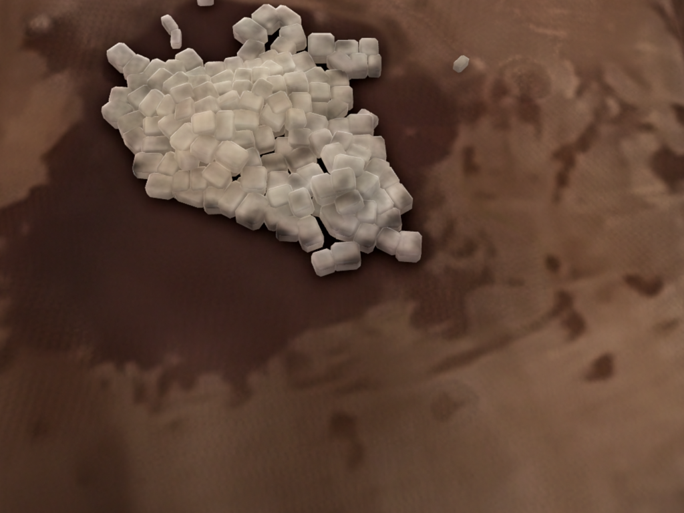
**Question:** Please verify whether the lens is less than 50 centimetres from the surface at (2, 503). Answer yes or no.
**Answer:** Yes.

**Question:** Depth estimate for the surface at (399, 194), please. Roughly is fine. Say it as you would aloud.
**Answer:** Twenty-seven centimetres.

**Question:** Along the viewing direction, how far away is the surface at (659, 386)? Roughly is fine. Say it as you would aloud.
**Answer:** Twenty-five centimetres.

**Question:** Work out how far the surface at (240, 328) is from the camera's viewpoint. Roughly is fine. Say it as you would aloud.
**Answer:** Twenty-six centimetres.

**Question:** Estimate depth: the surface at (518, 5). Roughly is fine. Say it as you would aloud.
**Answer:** Thirty-one centimetres.

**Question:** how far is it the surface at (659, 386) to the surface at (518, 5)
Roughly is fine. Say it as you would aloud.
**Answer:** Twelve centimetres.

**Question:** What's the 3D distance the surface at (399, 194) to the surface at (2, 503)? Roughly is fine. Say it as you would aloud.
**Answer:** Twelve centimetres.

